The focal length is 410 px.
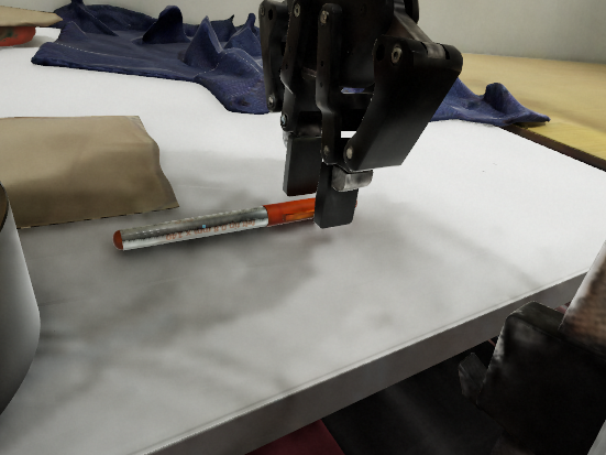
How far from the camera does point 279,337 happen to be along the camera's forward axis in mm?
167

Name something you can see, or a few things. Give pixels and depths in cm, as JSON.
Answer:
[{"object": "silver orange pen", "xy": [173, 230], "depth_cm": 21.0}, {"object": "brown paper", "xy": [106, 152], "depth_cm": 29.6}, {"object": "blue cloth", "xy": [121, 50], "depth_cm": 59.3}]

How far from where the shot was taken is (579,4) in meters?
1.393

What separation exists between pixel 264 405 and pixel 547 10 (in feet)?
5.421

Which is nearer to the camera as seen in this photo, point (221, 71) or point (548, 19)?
point (221, 71)

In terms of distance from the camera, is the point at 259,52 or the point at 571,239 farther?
the point at 259,52

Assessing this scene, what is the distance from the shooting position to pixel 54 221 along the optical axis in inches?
8.60

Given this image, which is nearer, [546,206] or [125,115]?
[546,206]

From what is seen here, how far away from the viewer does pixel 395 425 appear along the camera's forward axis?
0.935 metres

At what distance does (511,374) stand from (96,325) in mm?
152

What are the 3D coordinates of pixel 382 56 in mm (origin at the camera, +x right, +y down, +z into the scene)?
(30, -65, 155)

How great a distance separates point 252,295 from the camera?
0.615 feet

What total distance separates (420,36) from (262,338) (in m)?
0.131

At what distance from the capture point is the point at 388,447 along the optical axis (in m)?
0.888

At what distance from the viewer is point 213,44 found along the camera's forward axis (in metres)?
0.541

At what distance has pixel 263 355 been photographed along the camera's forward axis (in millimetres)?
159

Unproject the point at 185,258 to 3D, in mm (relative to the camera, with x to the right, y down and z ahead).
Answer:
(-56, 15, 207)

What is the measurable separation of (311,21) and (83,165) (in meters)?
0.173
